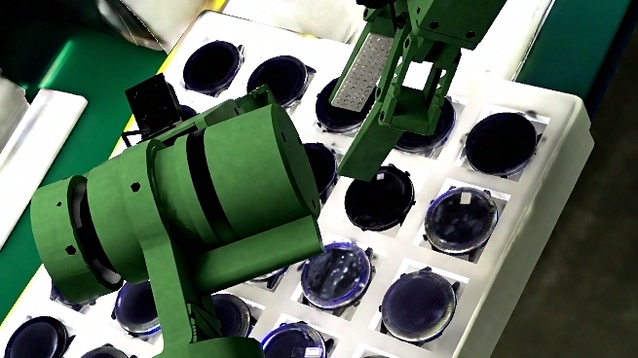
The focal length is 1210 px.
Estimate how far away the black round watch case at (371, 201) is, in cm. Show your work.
Physical span ≈ 5.1 cm
Edges: (345, 209), (414, 189)
Span in the image = √((414 − 345)² + (209 − 189)²) = 72 px
Distance from the camera = focal length × physical span ÷ span in the image = 1210 × 5.1 ÷ 72 = 85.7 cm
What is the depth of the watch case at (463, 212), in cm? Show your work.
Physical span ≈ 5.0 cm
Edges: (450, 255), (471, 187)
Span in the image = √((471 − 450)² + (255 − 187)²) = 71 px
Distance from the camera = focal length × physical span ÷ span in the image = 1210 × 5.0 ÷ 71 = 85.2 cm
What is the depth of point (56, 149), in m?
1.043
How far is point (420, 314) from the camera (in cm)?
77.9
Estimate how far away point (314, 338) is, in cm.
79.6
